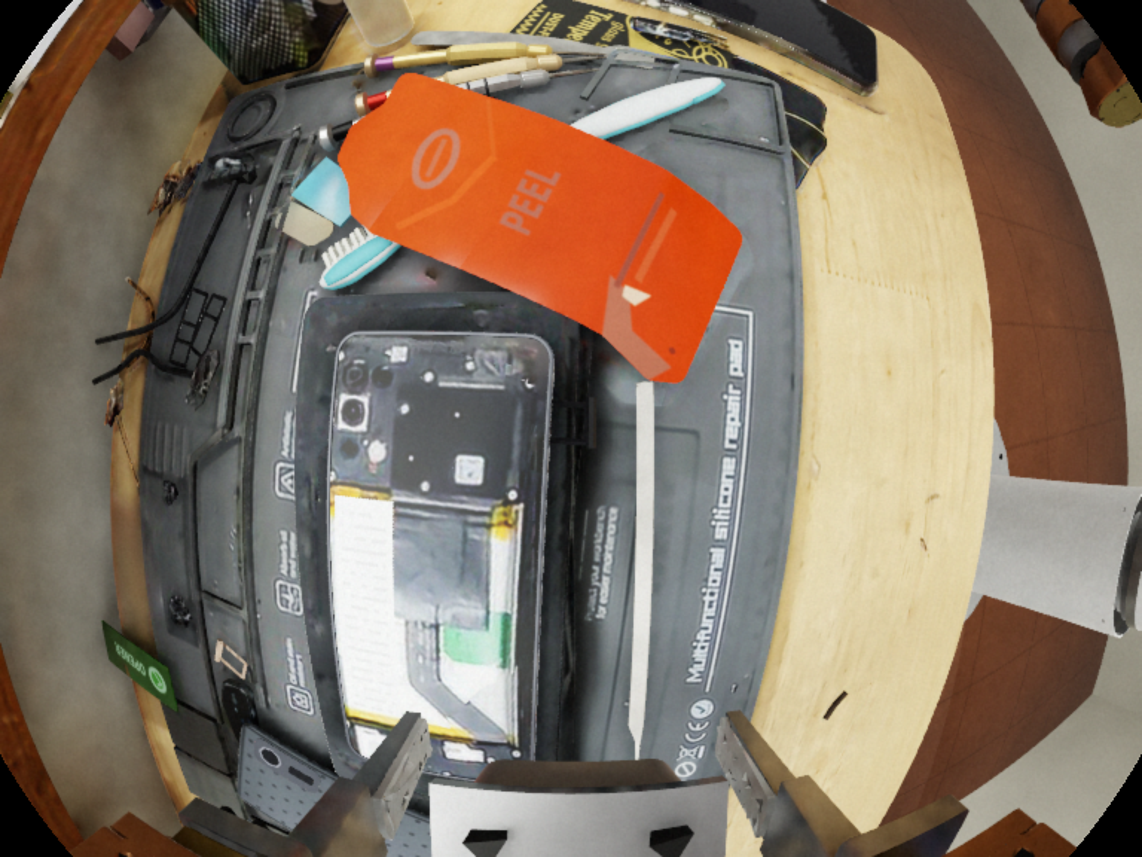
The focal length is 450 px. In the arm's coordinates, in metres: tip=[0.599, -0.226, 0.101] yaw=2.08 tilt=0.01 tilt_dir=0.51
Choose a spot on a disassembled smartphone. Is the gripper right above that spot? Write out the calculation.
Disassembled smartphone: at (408, 607)
Spot straight below the gripper: (573, 679)
Gap right in the picture ≈ -0.055 m
Gap up in the picture ≈ 0.032 m
Picture right, in the arm's axes = (cos(yaw), sin(yaw)) = (cos(2.08), sin(2.08)) = (-0.487, 0.873)
Picture up, in the arm's axes = (-sin(yaw), cos(yaw)) = (-0.873, -0.487)
Move = gap right × picture right + gap up × picture up = -0.055 × (-0.487, 0.873) + 0.032 × (-0.873, -0.487) = (-0.001, -0.064) m
New position = tip + move = (0.599, -0.226) + (-0.001, -0.064) = (0.598, -0.290) m
Length of the move = √((-0.001)² + (-0.064)²) = 0.064 m
Lined up (within 0.02 m)? 0.064 ≥ 0.02, so no
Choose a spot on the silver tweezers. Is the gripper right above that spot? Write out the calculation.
Silver tweezers: at (649, 484)
Spot straight below the gripper: (573, 679)
Gap right in the picture ≈ 0.026 m
Gap up in the picture ≈ 0.074 m
Picture right, in the arm's axes = (cos(yaw), sin(yaw)) = (cos(2.08), sin(2.08)) = (-0.487, 0.873)
Picture up, in the arm's axes = (-sin(yaw), cos(yaw)) = (-0.873, -0.487)
Move = gap right × picture right + gap up × picture up = 0.026 × (-0.487, 0.873) + 0.074 × (-0.873, -0.487) = (-0.077, -0.013) m
New position = tip + move = (0.599, -0.226) + (-0.077, -0.013) = (0.522, -0.239) m
Length of the move = √((-0.077)² + (-0.013)²) = 0.078 m
Lined up (within 0.02 m)? 0.078 ≥ 0.02, so no
